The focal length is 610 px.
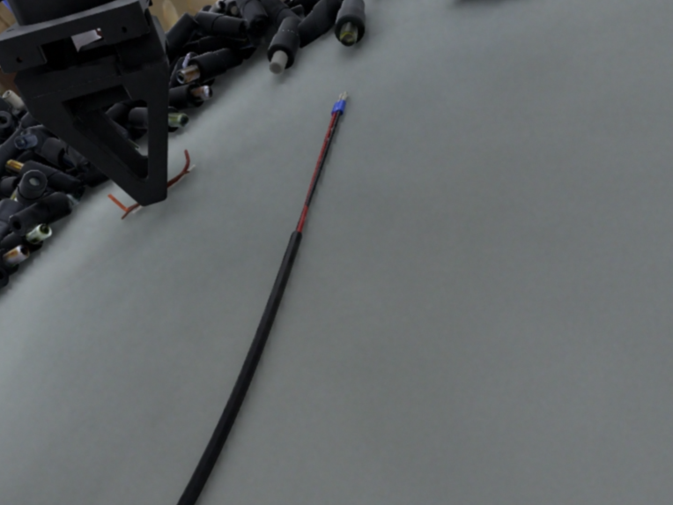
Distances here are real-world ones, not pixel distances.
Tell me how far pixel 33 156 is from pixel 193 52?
15.2 centimetres

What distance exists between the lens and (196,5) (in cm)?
67.3

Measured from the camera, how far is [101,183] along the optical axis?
0.44 m

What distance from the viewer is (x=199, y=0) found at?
2.188 ft

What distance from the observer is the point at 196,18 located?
17.69 inches

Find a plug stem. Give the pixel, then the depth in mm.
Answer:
(247,3), 442 mm

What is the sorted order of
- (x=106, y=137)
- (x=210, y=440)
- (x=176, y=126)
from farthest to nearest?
(x=176, y=126) → (x=106, y=137) → (x=210, y=440)

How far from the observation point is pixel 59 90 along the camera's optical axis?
0.28 m

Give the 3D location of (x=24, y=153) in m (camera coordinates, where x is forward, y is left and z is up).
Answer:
(0.472, 0.241, 0.076)

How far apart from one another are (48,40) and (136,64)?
0.132 ft

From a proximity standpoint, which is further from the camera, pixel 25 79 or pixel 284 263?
pixel 25 79

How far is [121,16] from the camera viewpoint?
259 mm

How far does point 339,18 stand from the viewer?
350mm

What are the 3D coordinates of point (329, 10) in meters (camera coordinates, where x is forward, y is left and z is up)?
(0.393, 0.004, 0.155)

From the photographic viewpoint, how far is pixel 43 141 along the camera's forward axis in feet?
1.45

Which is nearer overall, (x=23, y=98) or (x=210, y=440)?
(x=210, y=440)

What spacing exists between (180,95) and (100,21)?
0.18m

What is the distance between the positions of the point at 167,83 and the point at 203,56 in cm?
15.0
